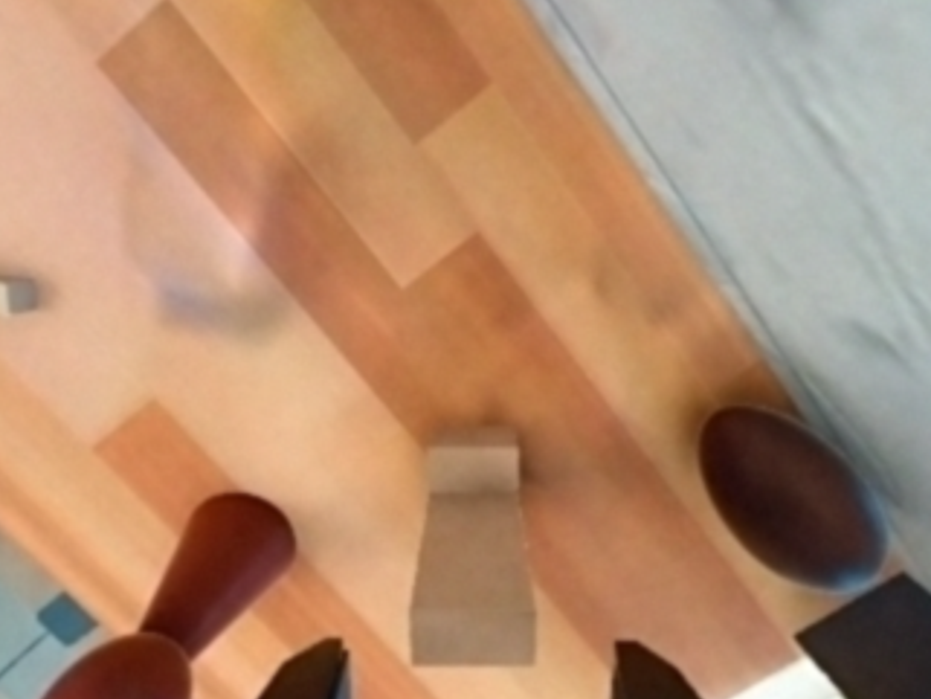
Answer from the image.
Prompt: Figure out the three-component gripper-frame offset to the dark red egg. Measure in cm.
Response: Move 7.4 centimeters to the right, 1.5 centimeters up and 3.4 centimeters forward.

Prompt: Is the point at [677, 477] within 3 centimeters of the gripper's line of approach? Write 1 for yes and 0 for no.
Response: 0

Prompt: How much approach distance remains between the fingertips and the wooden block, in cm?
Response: Around 3.0 centimeters forward.

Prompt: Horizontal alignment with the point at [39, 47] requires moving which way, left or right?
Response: I'd say left.

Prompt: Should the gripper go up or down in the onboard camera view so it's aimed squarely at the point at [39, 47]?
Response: In the picture, up.

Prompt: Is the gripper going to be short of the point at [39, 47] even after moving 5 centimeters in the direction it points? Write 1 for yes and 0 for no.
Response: 1

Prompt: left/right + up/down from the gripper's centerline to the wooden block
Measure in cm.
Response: Move 0.1 centimeters to the right and 0.5 centimeters up.

